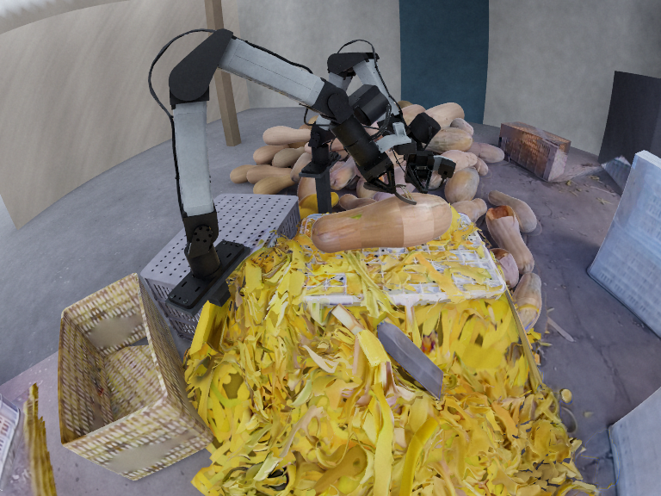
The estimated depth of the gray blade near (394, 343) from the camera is 573mm.
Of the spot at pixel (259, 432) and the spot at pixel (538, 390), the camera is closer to the spot at pixel (259, 432).
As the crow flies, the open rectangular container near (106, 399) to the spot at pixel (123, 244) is 960mm.
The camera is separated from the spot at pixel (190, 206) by 463mm.
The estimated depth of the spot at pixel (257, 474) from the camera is 477mm.
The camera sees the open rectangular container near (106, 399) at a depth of 643mm.
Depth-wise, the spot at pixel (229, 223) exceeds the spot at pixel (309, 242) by 125mm.
